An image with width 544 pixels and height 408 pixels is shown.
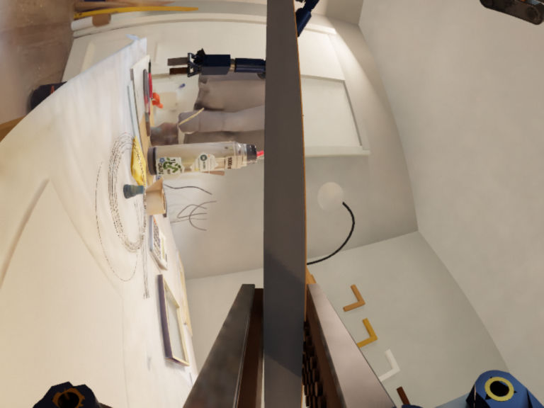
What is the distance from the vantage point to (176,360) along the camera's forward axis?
474mm

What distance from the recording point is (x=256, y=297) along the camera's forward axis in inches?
2.84

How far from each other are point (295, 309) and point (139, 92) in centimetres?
60.3

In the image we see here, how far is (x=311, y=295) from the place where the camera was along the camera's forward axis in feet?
0.23

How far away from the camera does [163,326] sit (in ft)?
1.57

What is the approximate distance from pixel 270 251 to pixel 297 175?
0.071 feet

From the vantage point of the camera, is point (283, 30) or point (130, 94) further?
point (130, 94)

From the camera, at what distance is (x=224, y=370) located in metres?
0.04

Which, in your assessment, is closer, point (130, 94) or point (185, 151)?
point (130, 94)

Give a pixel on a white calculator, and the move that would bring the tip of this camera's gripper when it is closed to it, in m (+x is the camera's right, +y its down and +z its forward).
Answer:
(154, 236), offset (-0.300, 0.045, 0.487)

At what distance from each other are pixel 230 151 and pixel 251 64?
28.2cm

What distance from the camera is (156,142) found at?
65.2 cm

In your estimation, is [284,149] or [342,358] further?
[284,149]

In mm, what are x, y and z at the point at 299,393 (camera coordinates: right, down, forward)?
(8, 56, 57)

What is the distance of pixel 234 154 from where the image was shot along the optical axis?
661 millimetres

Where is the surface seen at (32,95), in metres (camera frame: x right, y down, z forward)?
(-1.393, -0.628, 0.831)

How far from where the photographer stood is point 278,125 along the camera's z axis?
6.9 cm
